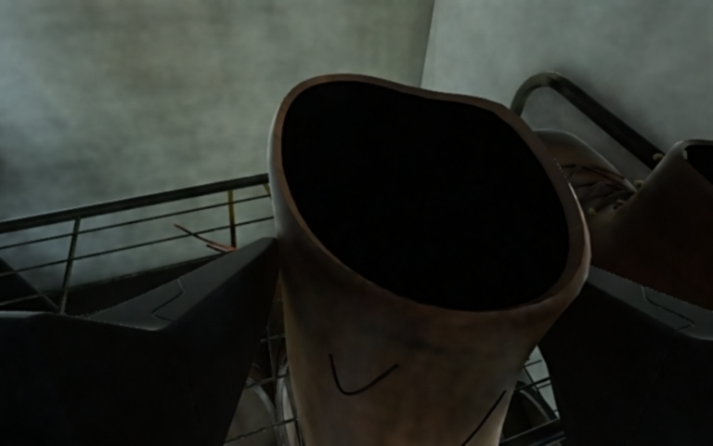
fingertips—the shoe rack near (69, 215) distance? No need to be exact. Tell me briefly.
approx 35 centimeters
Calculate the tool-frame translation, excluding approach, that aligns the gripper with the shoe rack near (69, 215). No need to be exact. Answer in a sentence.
You'd move 26 centimeters left and 8 centimeters down.
